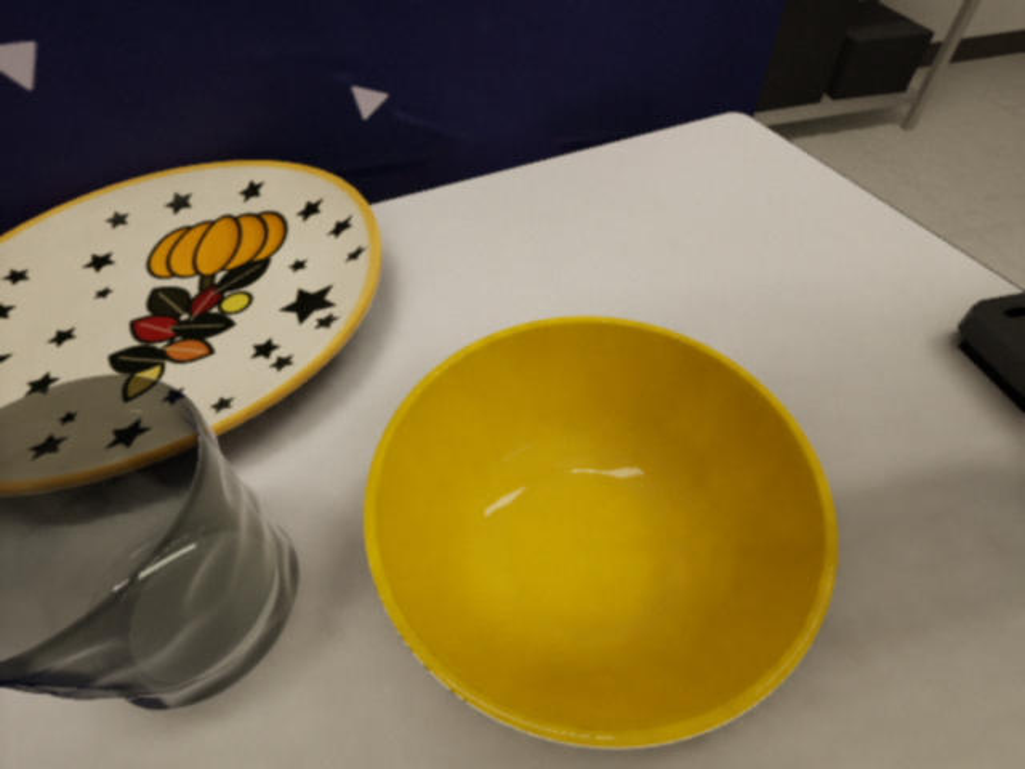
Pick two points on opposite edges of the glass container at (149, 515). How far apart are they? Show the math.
True size ≈ 9.0 cm
Edge pixels: (149, 378), (149, 709)
Size in pixels = 709 - 378 = 331 px
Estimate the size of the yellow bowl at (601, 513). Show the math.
True size ≈ 11.4 cm
Edge pixels: (363, 531), (837, 531)
Size in pixels = 837 - 363 = 474 px
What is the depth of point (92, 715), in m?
0.156
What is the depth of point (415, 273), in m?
0.280
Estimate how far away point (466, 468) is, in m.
0.179
